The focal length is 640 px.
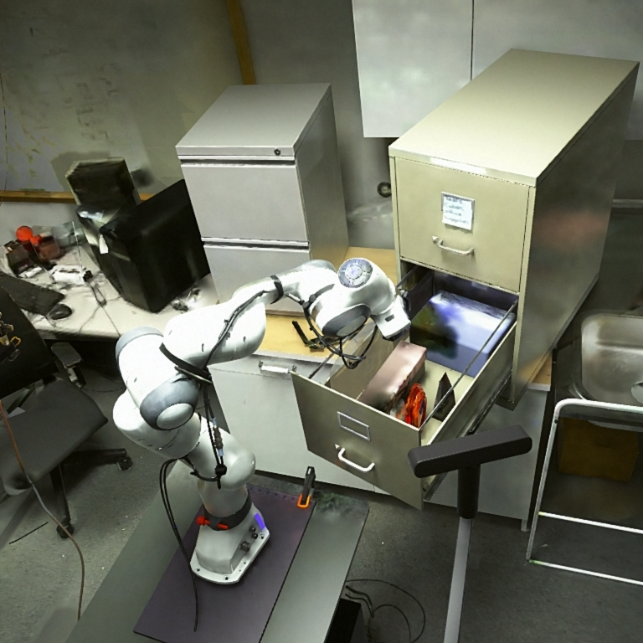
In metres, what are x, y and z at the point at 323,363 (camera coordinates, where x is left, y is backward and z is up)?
(-0.005, -1.602, -0.106)

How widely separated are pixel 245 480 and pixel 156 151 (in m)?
2.03

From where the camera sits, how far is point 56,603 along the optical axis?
2573mm

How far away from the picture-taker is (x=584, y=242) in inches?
76.76

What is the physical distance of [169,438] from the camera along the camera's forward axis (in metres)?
1.27

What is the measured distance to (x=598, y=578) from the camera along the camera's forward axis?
238.2 cm

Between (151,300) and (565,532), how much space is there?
192.0 centimetres

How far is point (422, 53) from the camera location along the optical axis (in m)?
2.09

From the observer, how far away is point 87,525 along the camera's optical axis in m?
2.83

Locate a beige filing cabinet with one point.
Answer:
[536,141]

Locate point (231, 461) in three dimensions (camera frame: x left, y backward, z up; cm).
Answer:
(19.3, -137.9, -30.1)

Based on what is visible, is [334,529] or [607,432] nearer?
[334,529]

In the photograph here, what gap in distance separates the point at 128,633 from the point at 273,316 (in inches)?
45.45

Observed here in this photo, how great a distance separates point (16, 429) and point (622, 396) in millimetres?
2342

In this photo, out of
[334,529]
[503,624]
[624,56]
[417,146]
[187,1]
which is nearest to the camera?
[417,146]

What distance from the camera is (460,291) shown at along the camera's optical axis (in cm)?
195.1

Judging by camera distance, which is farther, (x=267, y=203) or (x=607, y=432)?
(x=607, y=432)

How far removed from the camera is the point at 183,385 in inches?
44.85
